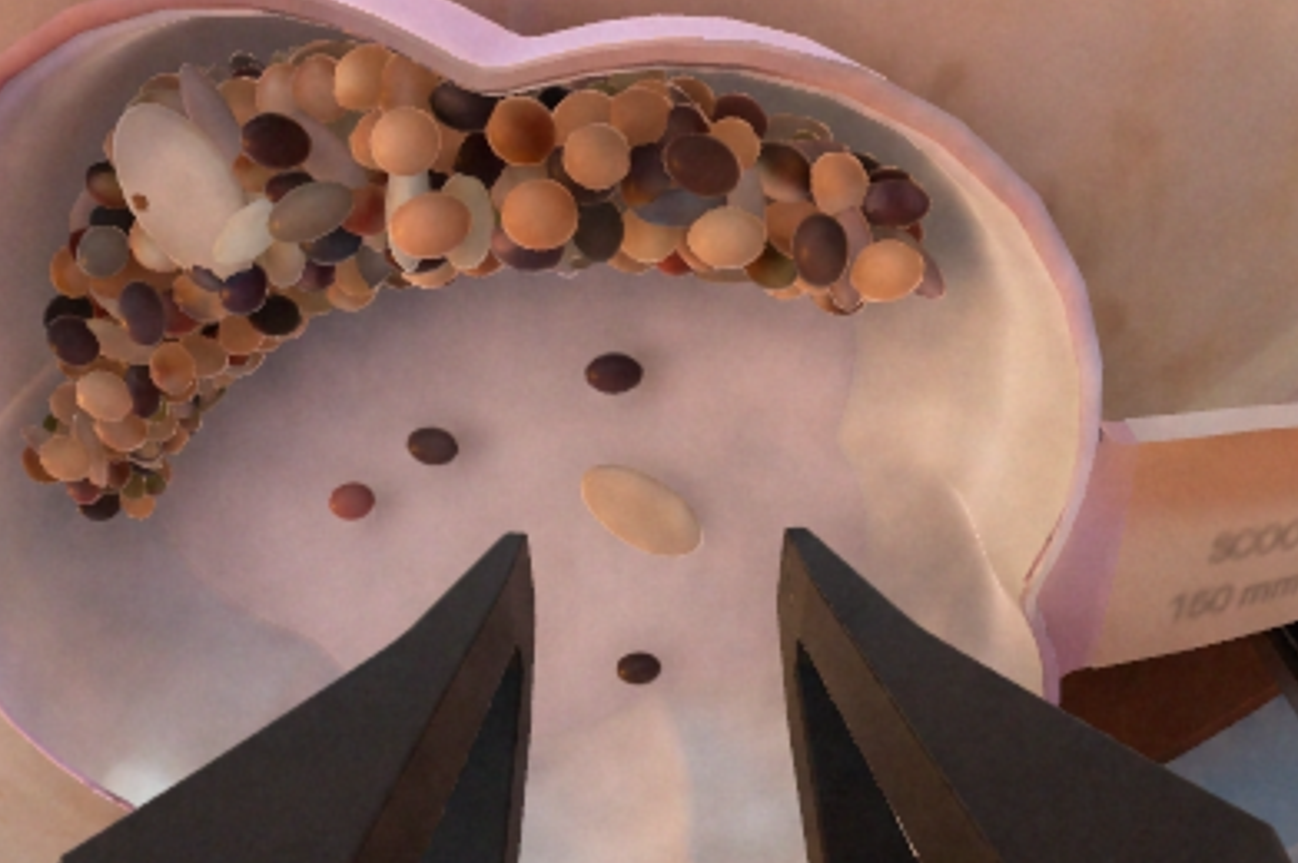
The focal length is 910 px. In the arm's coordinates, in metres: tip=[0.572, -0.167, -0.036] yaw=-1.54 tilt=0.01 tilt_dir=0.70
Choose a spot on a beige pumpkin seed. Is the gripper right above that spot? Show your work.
Beige pumpkin seed: at (625, 496)
Where the gripper would land: (655, 525)
Error right in the picture ≈ -0.004 m
Error up in the picture ≈ 0.005 m
Picture right, in the arm's axes = (cos(yaw), sin(yaw)) = (cos(-1.54), sin(-1.54)) = (0.031, -1.000)
Picture up, in the arm's axes = (-sin(yaw), cos(yaw)) = (1.000, 0.031)
Move = error right × picture right + error up × picture up = -0.004 × (0.031, -1.000) + 0.005 × (1.000, 0.031) = (0.005, 0.004) m
New position = tip + move = (0.572, -0.167) + (0.005, 0.004) = (0.577, -0.163) m
Distance to move = √(0.005² + 0.004²) = 0.006 m
Lined up (within 0.02 m)? 0.006 < 0.02, so yes
